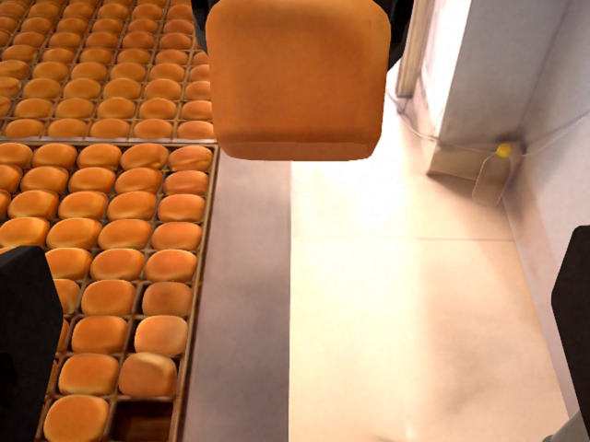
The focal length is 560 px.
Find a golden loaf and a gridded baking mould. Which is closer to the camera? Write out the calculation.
Golden loaf: at (178, 296), depth ≈ 65.0 cm
Gridded baking mould: at (18, 96), depth ≈ 91.2 cm
Depths: 65.0 < 91.2
Closer: golden loaf
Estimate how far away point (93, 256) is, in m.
0.702
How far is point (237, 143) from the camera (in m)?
0.163
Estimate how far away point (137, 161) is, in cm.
79.6
